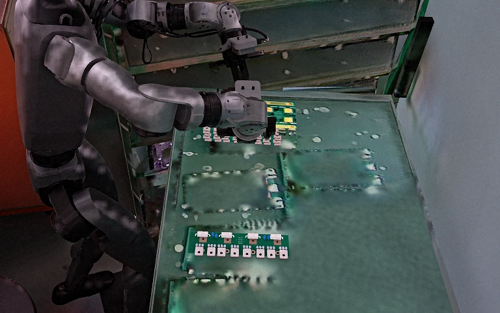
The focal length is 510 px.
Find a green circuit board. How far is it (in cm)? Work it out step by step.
Pixel: (206, 238)
Edges: (188, 243), (289, 247)
Apparent span = √((289 - 188)² + (247 - 243)²) = 101 px
Real span ≈ 18.4 cm
Distance = focal length · real span / apparent span = 510 · 18.4 / 101 = 92.9 cm
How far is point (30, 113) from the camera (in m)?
0.94
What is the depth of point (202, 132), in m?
1.10
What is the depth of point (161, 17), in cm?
112.1
